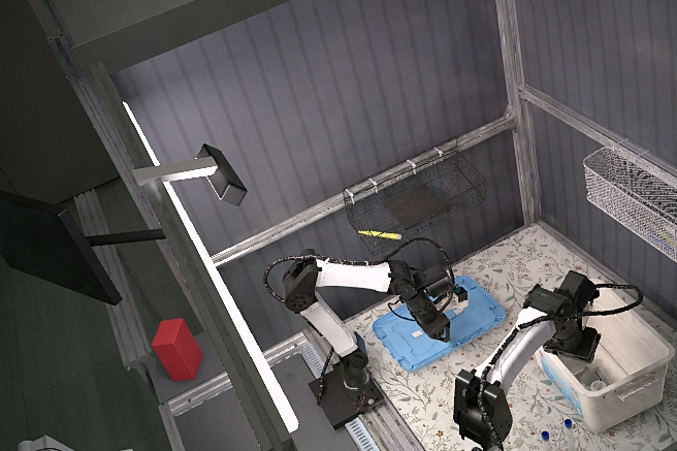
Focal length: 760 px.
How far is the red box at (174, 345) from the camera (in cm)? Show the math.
Physical size ≈ 19.1 cm
Edges: (161, 321), (193, 378)
Size in pixels = √((193 − 161)² + (378 − 321)²) = 65 px
Depth = focal length × physical size / size in pixels = 760 × 19.1 / 65 = 223.3 cm
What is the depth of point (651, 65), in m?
1.61
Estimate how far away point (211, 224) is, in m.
1.96
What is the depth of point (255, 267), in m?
2.09
